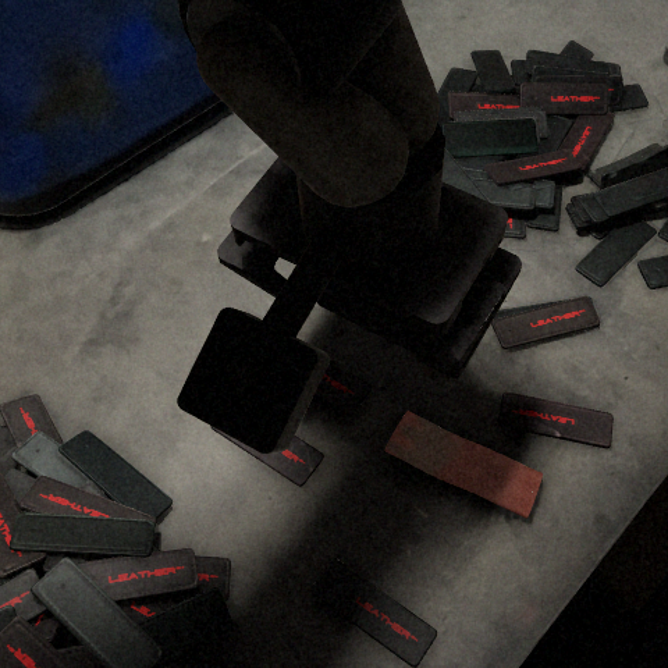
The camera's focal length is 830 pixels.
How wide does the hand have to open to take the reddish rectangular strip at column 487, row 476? 0.028m
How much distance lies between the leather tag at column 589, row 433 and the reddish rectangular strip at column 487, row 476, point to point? 0.067m
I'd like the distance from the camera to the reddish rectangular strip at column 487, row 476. 0.457m
